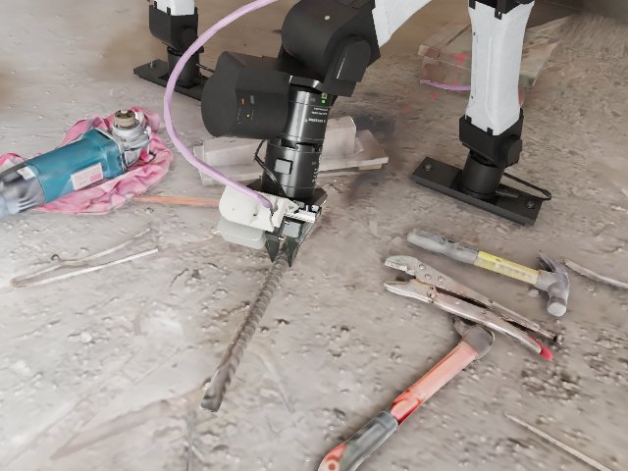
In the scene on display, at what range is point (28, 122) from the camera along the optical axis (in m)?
0.90

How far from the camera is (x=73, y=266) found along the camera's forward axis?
65.2cm

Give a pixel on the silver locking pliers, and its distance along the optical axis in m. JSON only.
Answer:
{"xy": [493, 312], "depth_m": 0.657}

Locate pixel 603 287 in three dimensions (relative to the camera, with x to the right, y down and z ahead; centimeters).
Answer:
(40.9, 7.4, 73.5)

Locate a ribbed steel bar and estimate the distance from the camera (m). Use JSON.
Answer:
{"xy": [248, 331], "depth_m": 0.522}

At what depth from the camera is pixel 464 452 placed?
1.706 ft

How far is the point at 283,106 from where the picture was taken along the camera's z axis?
475 millimetres

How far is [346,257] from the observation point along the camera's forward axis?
72.4 cm

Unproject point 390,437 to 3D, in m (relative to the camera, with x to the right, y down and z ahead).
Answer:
(0.076, 0.203, 0.523)

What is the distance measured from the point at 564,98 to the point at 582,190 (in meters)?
0.41

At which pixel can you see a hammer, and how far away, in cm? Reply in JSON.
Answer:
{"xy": [471, 351], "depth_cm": 60.1}

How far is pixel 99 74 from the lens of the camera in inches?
42.28

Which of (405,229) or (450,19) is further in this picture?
(450,19)

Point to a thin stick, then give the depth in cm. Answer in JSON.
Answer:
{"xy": [595, 464], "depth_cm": 51.7}

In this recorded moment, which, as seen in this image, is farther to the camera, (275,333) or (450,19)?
(450,19)

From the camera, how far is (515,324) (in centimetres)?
65.3

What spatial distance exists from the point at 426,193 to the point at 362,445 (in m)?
0.48

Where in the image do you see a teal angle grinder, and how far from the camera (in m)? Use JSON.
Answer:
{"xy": [71, 172], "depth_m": 0.723}

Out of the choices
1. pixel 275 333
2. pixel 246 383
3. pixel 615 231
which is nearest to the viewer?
pixel 246 383

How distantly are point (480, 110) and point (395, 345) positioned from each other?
355 mm

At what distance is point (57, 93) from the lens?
38.97 inches

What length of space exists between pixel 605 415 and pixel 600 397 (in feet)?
0.07
